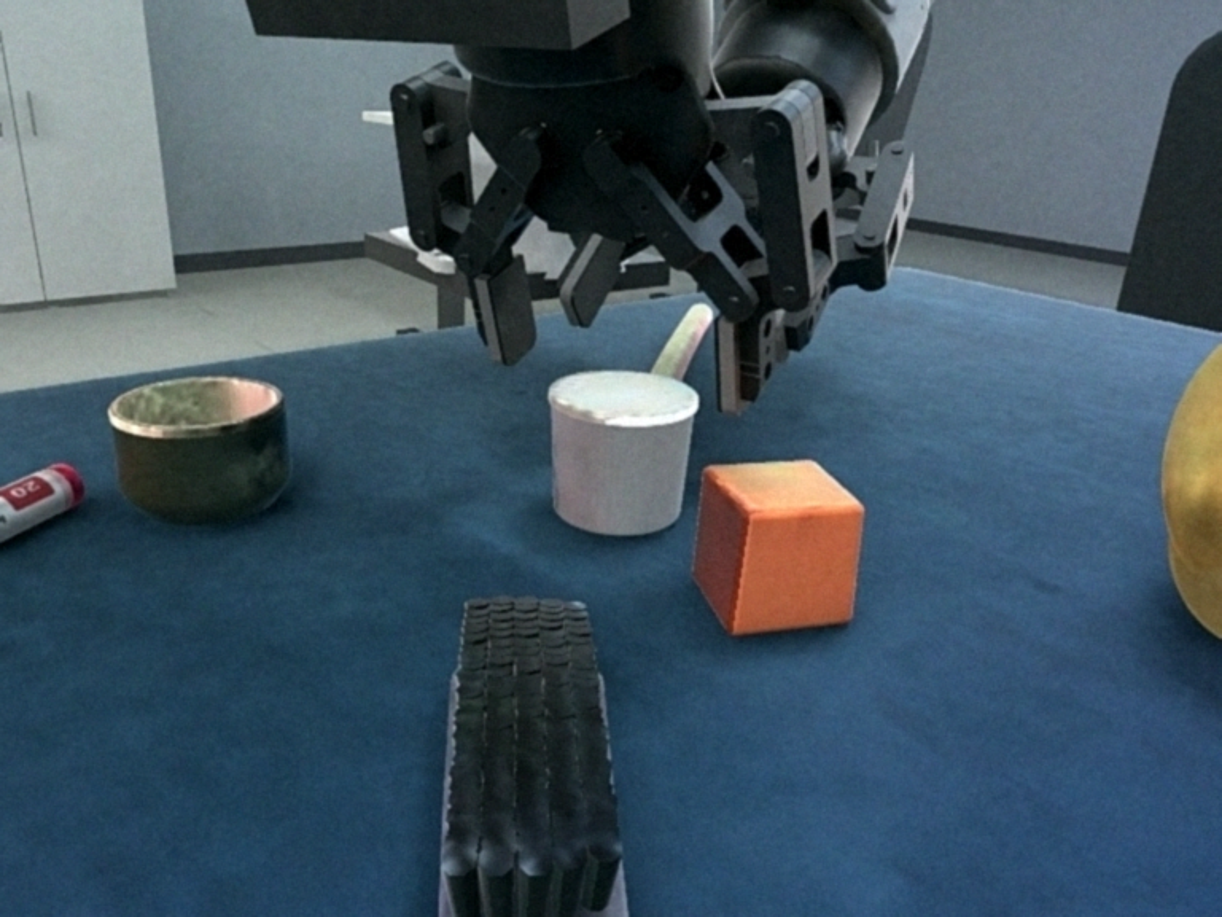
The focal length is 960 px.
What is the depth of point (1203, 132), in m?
1.18
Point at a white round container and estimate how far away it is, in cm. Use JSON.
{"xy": [594, 492], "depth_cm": 34.3}
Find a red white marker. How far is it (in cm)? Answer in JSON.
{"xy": [56, 484], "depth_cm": 33.6}
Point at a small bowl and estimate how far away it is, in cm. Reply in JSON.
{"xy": [167, 465], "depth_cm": 32.5}
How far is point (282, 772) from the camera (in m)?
0.23
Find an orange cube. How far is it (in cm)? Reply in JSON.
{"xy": [788, 573], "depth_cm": 28.6}
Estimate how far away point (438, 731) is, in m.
0.24
